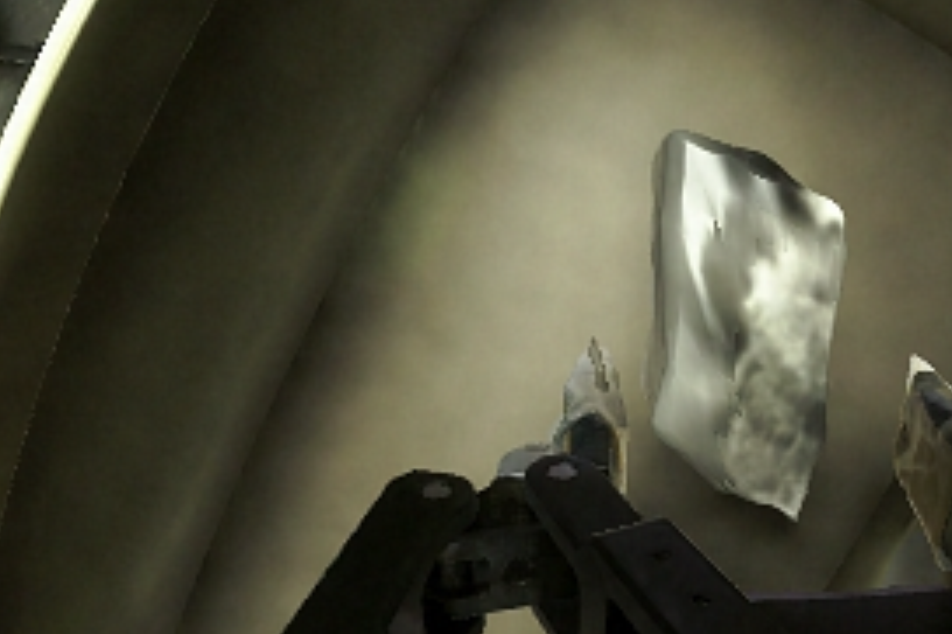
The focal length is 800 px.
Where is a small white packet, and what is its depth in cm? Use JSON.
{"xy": [740, 211], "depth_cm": 17.9}
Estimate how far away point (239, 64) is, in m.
0.139
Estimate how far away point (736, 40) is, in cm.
25.1
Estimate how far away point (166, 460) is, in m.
0.196
